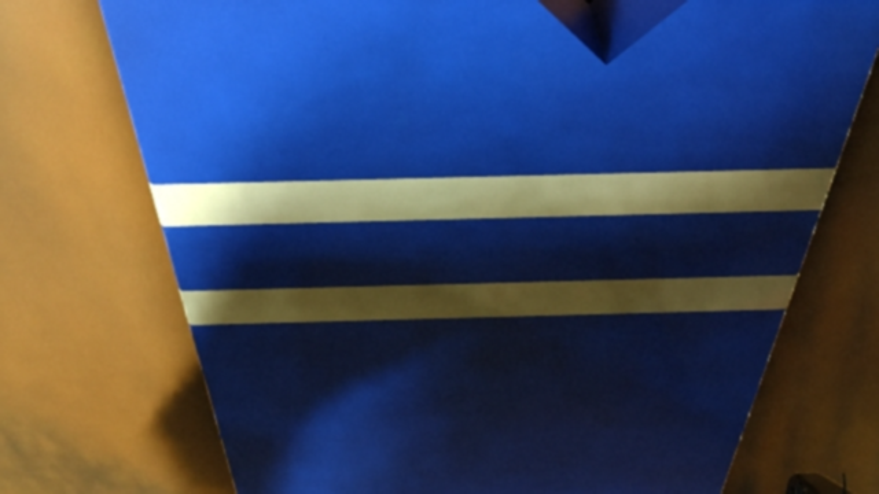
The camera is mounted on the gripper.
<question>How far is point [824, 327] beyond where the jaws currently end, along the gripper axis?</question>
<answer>0.5 cm</answer>
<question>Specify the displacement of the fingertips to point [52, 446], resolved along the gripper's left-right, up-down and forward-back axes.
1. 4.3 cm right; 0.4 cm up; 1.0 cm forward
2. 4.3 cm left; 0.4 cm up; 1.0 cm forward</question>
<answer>2.</answer>
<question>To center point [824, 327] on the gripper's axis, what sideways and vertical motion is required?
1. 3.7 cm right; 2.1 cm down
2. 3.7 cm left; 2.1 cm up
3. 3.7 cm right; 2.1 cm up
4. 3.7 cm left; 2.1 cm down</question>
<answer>3.</answer>
